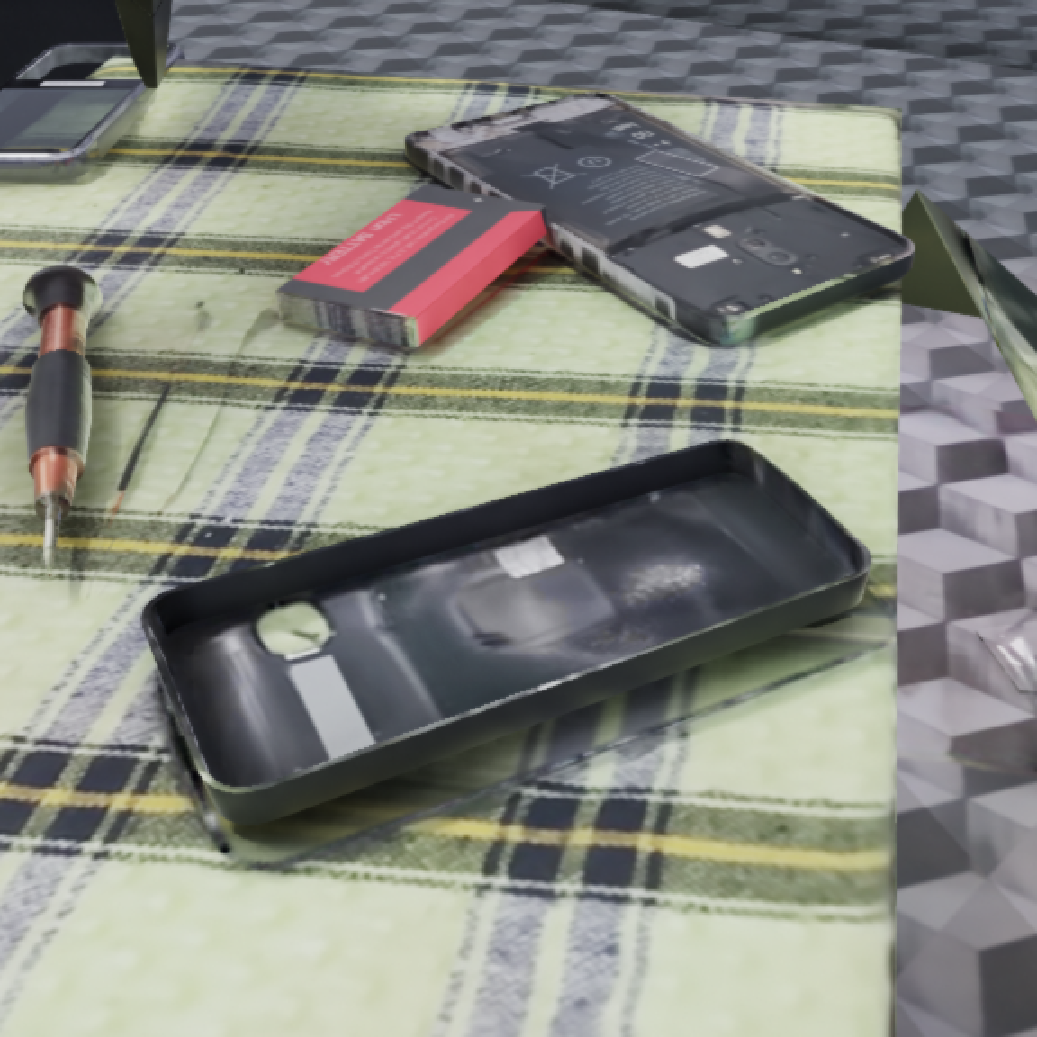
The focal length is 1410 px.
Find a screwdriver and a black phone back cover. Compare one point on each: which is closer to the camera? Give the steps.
Screwdriver: pixel (65, 389), depth ≈ 31.5 cm
Black phone back cover: pixel (409, 625), depth ≈ 26.1 cm
Compare the depths: 26.1 < 31.5
Closer to the camera: black phone back cover
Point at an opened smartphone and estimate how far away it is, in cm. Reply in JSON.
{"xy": [641, 175], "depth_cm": 42.5}
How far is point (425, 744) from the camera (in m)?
0.227
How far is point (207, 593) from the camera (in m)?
0.256
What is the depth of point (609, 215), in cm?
40.5
